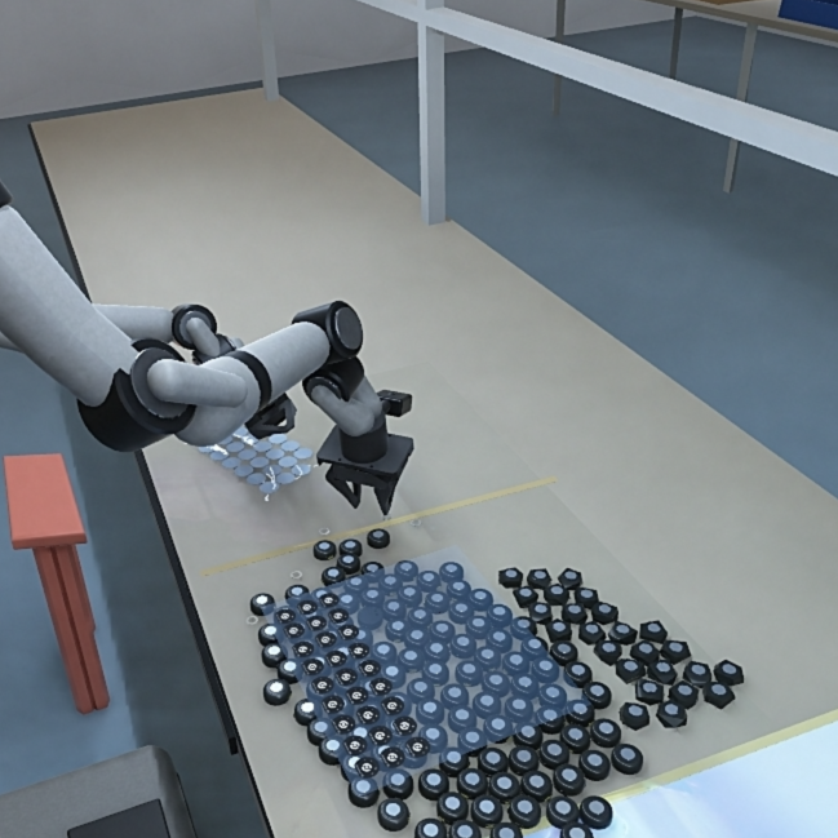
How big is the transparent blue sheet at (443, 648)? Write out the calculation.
Actual size ~ 25.6 cm
Edges: (308, 702), (520, 618)
Size in pixels = sqrt((520 - 308)**2 + (702 - 618)**2) = 228 px
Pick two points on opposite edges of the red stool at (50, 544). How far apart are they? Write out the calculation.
Actual size ~ 54.1 cm
Edges: (25, 455), (97, 710)
Size in pixels = sqrt((97 - 25)**2 + (710 - 455)**2) = 265 px
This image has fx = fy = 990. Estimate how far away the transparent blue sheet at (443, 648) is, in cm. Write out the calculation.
Depth = focal length * actual size / size in pixels = 990 * 25.6 / 228 = 111.2 cm
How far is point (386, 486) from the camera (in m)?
1.145
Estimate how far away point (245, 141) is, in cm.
288.0
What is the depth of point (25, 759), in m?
1.935
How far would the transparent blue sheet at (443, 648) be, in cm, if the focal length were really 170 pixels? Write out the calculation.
Depth = focal length * actual size / size in pixels = 170 * 25.6 / 228 = 19.1 cm
